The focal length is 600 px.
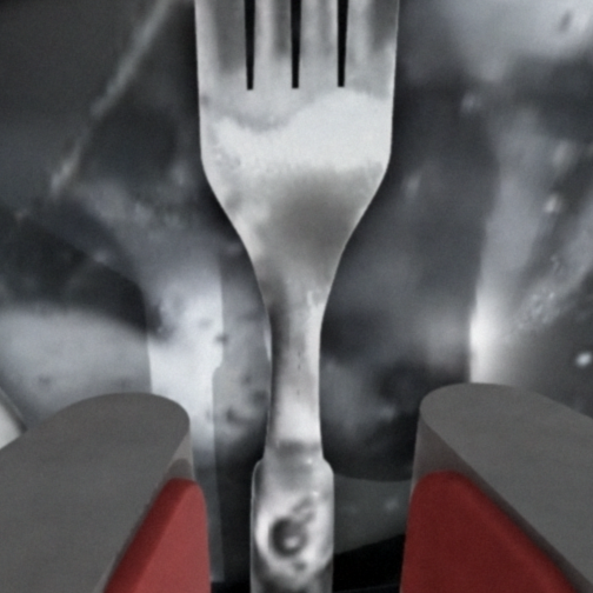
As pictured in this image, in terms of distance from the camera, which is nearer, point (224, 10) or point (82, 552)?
point (82, 552)

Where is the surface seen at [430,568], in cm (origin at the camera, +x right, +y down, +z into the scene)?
(1.6, 3.3, 7.2)

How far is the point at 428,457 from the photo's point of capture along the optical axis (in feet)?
0.25

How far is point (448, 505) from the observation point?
67 millimetres

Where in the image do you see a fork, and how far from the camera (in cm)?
[252,159], 7.7 cm

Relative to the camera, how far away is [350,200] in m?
0.08

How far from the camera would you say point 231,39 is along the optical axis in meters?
0.07

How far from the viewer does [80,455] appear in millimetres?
67

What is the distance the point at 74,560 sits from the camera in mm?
51

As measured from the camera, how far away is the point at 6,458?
6.6 cm

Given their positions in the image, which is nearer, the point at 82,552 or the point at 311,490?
the point at 82,552

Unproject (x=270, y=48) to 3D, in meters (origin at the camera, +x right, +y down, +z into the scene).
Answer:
(-0.003, -0.029, 0.074)

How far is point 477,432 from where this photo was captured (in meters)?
0.07

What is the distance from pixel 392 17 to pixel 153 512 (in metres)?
0.06

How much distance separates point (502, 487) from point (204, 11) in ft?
0.21
